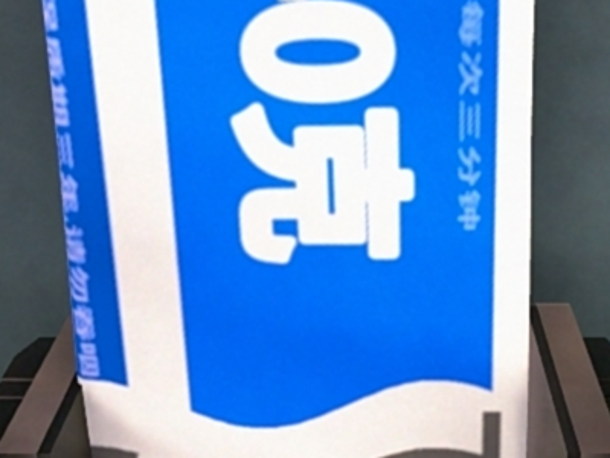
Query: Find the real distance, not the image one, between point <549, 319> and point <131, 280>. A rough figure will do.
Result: 6 centimetres
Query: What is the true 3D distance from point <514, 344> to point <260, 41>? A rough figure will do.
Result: 5 centimetres
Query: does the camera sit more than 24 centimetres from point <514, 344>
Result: no
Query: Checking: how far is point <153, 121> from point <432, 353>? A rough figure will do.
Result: 5 centimetres
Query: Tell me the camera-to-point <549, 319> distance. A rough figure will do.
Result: 14 centimetres
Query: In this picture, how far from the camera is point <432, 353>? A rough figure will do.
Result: 12 centimetres
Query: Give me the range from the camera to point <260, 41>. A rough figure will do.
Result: 11 centimetres
